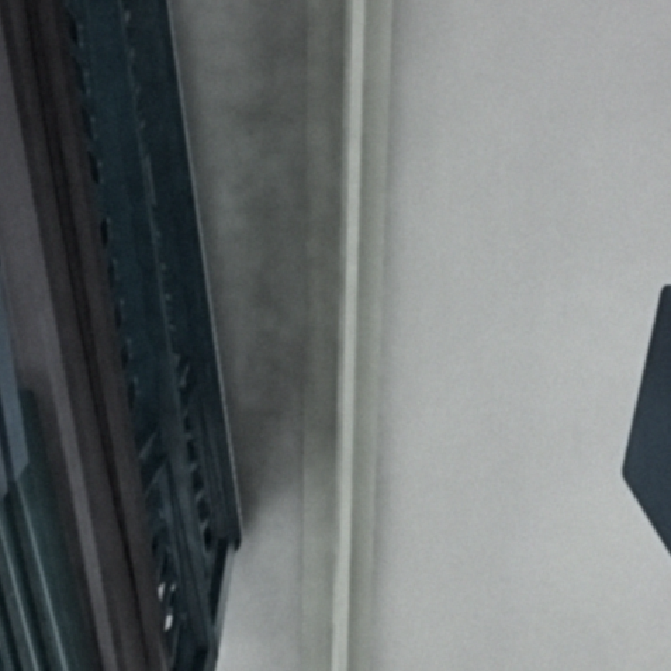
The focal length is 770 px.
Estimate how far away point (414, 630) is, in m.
0.326
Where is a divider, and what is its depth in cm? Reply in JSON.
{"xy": [352, 366], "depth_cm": 24.4}
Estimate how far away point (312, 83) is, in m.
0.261
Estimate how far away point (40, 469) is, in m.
0.129
